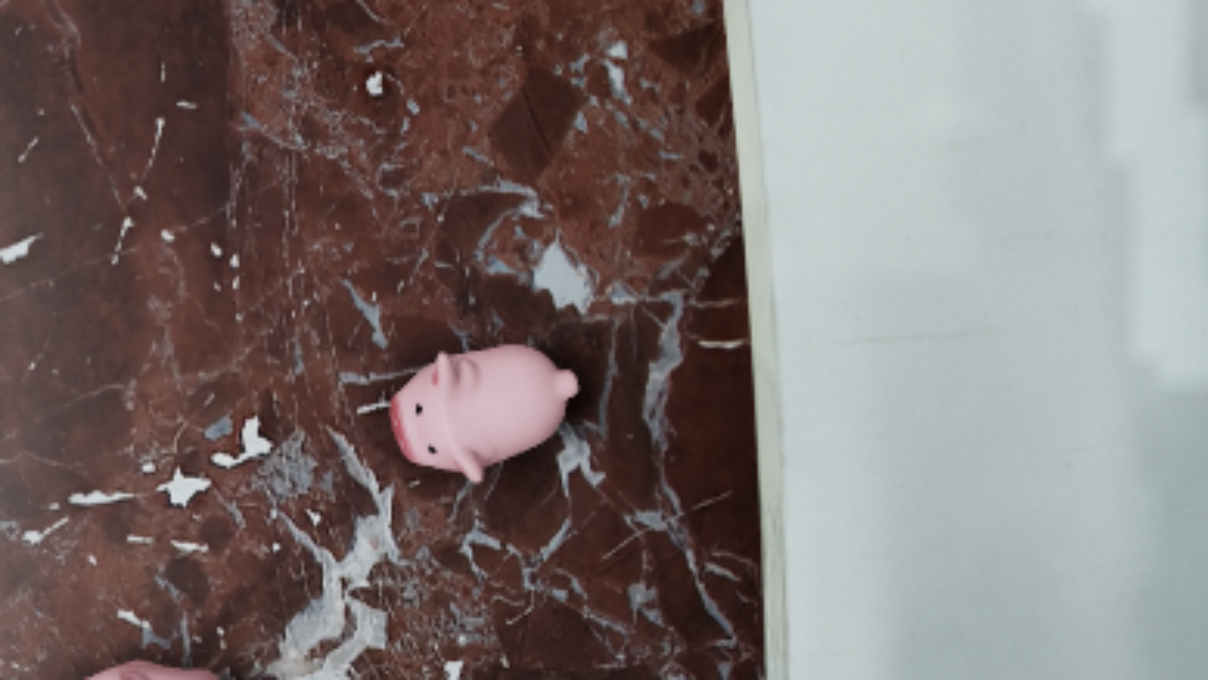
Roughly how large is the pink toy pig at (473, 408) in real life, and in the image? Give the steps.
Real size: about 4.7 cm
Endpoints: (404, 451), (552, 360)
Size in the image = sqrt((552 - 404)^2 + (451 - 360)^2) = 174 px
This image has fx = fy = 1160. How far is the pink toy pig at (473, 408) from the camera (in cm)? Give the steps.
Distance = focal length * real size / size in the image = 1160 * 4.7 / 174 = 31.3 cm
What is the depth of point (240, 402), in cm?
32.0
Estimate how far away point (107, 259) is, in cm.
31.2
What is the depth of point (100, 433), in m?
0.313
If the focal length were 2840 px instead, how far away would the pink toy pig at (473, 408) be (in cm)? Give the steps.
Distance = focal length * real size / size in the image = 2840 * 4.7 / 174 = 76.7 cm
